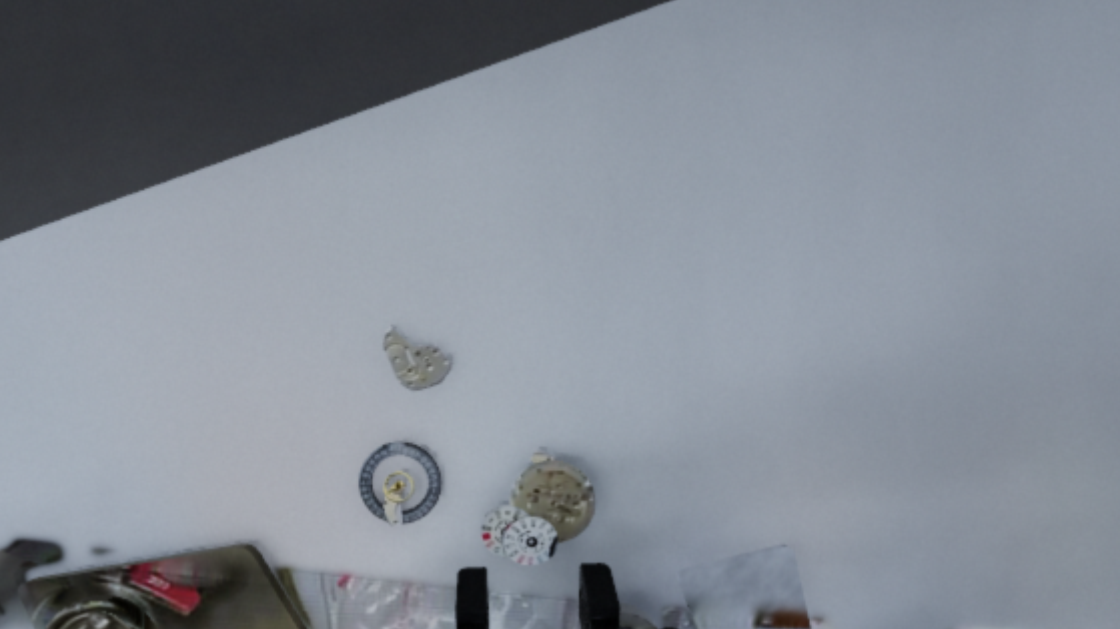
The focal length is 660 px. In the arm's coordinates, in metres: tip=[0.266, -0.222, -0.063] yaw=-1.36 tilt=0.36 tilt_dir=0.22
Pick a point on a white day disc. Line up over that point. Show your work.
White day disc: at (529, 541)
Going straight down, the gripper lands at: (529, 565)
Offset right in the image ≈ 0.000 m
Offset up in the image ≈ 0.009 m
Image right, in the arm's axes = (cos(yaw), sin(yaw)) = (cos(-1.36), sin(-1.36)) = (0.209, -0.978)
Image up, in the arm's axes = (-sin(yaw), cos(yaw)) = (0.978, 0.209)
Move = offset right × image right + offset up × image up = 0.000 × (0.209, -0.978) + 0.009 × (0.978, 0.209) = (0.009, 0.002) m
New position = tip + move = (0.266, -0.222) + (0.009, 0.002) = (0.275, -0.220) m
Distance to move = √(0.009² + 0.002²) = 0.009 m
Lined up before the move (within 0.02 m)? 0.009 < 0.02, so yes
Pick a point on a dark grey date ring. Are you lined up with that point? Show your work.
Dark grey date ring: at (433, 489)
Going straight down, the gripper lands at: (529, 565)
Offset right in the image ≈ -0.029 m
Offset up in the image ≈ 0.026 m
Image right, in the arm's axes = (cos(yaw), sin(yaw)) = (cos(-1.36), sin(-1.36)) = (0.209, -0.978)
Image up, in the arm's axes = (-sin(yaw), cos(yaw)) = (0.978, 0.209)
Move = offset right × image right + offset up × image up = -0.029 × (0.209, -0.978) + 0.026 × (0.978, 0.209) = (0.019, 0.034) m
New position = tip + move = (0.266, -0.222) + (0.019, 0.034) = (0.285, -0.188) m
Distance to move = √(0.019² + 0.034²) = 0.039 m
Lined up (within 0.02 m)? 0.039 ≥ 0.02, so no
